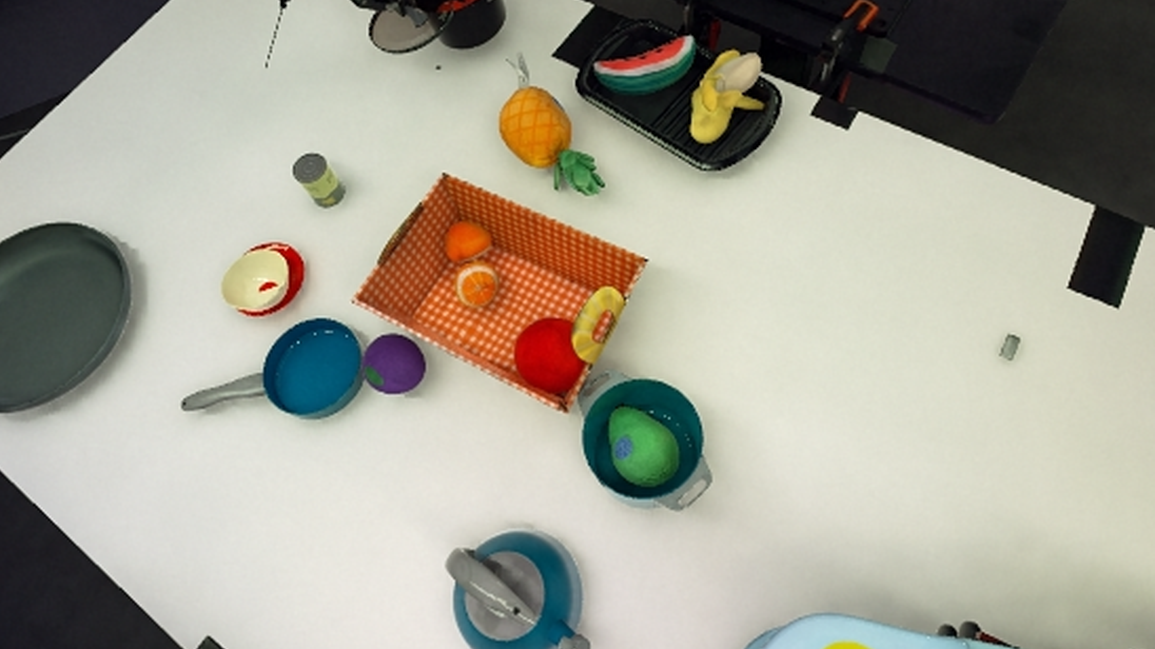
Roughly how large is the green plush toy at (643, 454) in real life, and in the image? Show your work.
Actual size ~ 7.2 cm
Edges: (643, 411), (643, 486)
Apparent size = 486 - 411 = 75 px
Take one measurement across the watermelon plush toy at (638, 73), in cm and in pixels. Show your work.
Actual size ~ 11.8 cm
Edges: (602, 84), (693, 57)
Apparent size = sqrt((693 - 602)**2 + (84 - 57)**2) = 95 px
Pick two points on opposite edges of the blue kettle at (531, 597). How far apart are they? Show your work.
Actual size ~ 12.2 cm
Edges: (453, 609), (583, 590)
Apparent size = sqrt((583 - 453)**2 + (609 - 590)**2) = 131 px
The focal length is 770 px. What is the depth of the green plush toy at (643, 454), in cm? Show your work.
Distance from the camera = focal length * actual size / apparent size = 770 * 7.2 / 75 = 73.9 cm
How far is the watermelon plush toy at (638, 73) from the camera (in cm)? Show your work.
Distance from the camera = focal length * actual size / apparent size = 770 * 11.8 / 95 = 95.6 cm
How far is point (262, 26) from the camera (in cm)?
116.0
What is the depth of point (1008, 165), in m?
1.737
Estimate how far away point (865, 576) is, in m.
0.719
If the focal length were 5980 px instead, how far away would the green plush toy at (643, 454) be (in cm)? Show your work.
Distance from the camera = focal length * actual size / apparent size = 5980 * 7.2 / 75 = 574.1 cm
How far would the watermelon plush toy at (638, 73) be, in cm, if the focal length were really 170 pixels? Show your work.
Distance from the camera = focal length * actual size / apparent size = 170 * 11.8 / 95 = 21.1 cm
